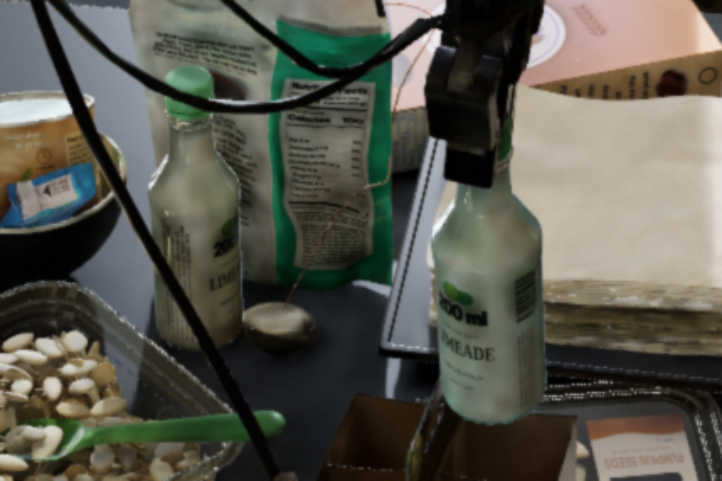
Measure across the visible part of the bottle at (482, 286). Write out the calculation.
Actual span: about 4.7 cm
Opposite edges: (436, 290), (543, 283)
Span in the image = sqrt((543 - 436)^2 + (290 - 283)^2) = 107 px
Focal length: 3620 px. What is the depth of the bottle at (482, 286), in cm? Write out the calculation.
Depth = focal length * actual span / span in the image = 3620 * 4.7 / 107 = 159.0 cm
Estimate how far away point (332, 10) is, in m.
1.918
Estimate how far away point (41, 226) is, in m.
1.960
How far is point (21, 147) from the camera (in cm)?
196.1
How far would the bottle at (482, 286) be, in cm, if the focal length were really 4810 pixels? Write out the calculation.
Depth = focal length * actual span / span in the image = 4810 * 4.7 / 107 = 211.3 cm
